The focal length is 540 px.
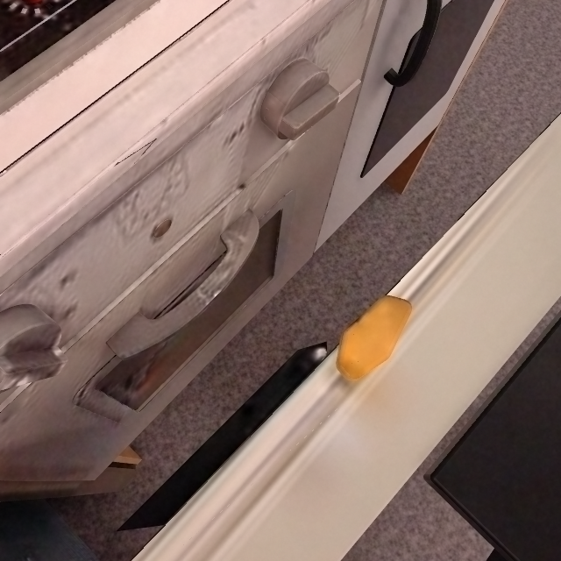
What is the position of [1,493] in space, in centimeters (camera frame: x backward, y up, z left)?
(-37.2, -14.6, 19.2)

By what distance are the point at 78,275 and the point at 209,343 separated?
294 millimetres

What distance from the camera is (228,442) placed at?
0.157 m

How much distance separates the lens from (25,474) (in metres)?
0.374

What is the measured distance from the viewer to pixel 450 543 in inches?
29.46

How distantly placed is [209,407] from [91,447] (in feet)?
1.122

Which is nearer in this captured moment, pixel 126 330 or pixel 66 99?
pixel 66 99

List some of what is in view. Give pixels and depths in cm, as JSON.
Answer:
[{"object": "oven knob", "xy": [282, 108], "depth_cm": 26.9}, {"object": "toy oven door", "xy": [281, 235], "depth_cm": 46.7}]

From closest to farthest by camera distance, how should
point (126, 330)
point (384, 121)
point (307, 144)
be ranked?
point (126, 330) < point (307, 144) < point (384, 121)

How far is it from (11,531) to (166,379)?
255 millimetres

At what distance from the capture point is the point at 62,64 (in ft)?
0.679

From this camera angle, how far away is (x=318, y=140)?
0.377 meters

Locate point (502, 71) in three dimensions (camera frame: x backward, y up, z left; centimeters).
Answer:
(-103.6, 40.1, -42.6)

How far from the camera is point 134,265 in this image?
0.952ft

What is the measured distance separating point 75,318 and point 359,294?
2.073 ft

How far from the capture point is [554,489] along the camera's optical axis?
0.144 meters

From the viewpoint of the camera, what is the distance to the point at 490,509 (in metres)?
0.141

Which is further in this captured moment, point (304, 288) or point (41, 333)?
point (304, 288)
